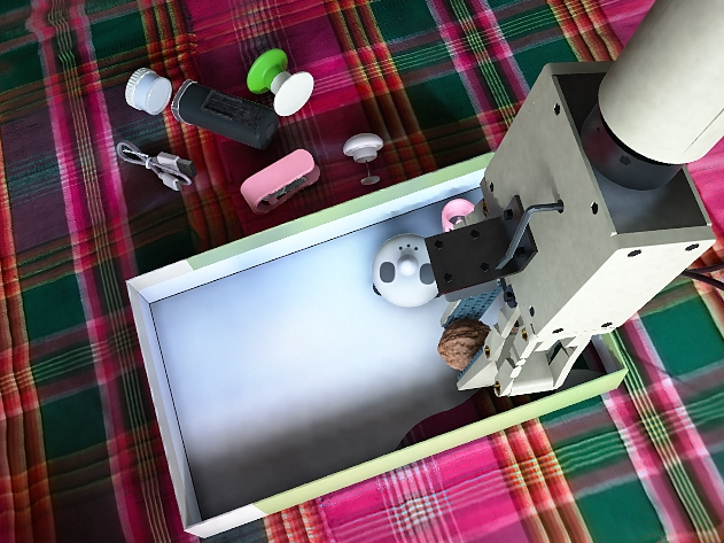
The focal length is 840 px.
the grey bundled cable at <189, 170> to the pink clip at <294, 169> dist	73 millimetres
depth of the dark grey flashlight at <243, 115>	552 millimetres
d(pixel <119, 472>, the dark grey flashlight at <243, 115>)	238 millimetres
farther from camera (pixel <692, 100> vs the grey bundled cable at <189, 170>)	The grey bundled cable at <189, 170>
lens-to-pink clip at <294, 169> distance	534 millimetres
